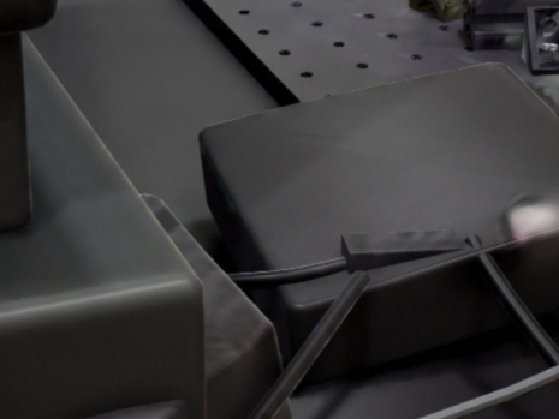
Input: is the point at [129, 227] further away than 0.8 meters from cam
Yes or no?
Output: No.
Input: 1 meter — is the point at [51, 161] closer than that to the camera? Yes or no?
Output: Yes.
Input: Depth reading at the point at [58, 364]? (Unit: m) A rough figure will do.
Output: 0.45 meters.
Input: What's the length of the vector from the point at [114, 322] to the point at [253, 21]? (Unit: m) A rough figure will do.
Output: 0.36 meters.
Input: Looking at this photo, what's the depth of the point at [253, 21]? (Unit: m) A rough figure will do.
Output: 0.80 meters.
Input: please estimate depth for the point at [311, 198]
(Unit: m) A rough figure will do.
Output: 0.59 meters.
